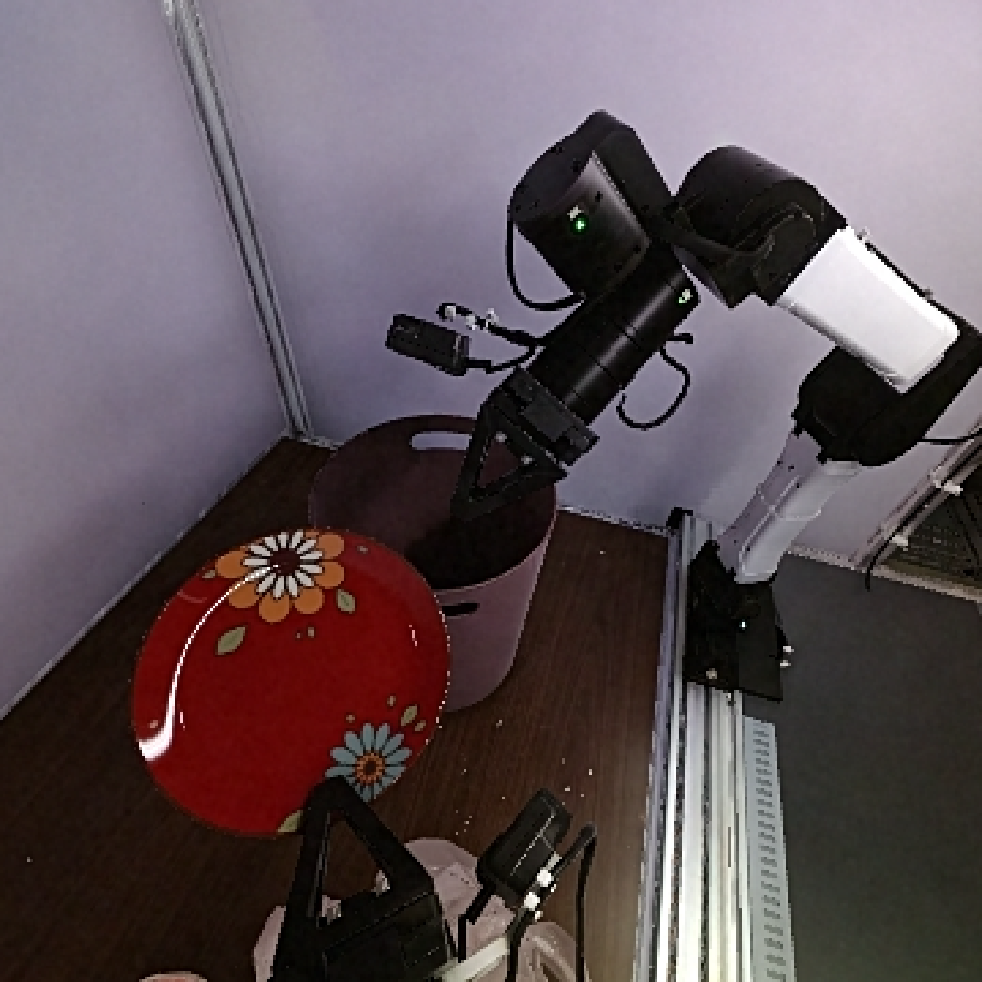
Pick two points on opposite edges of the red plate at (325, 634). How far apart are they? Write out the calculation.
True size ≈ 13.7 cm
Edge pixels: (232, 548), (329, 777)
Apparent size = sqrt((329 - 232)^2 + (777 - 548)^2) = 249 px
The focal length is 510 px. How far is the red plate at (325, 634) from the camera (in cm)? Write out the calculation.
Distance from the camera = focal length * true size / apparent size = 510 * 13.7 / 249 = 28.1 cm
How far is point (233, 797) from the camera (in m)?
0.26
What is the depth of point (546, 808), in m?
0.27
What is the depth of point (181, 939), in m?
0.45
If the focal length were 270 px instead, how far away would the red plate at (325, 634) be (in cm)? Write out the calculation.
Distance from the camera = focal length * true size / apparent size = 270 * 13.7 / 249 = 14.9 cm
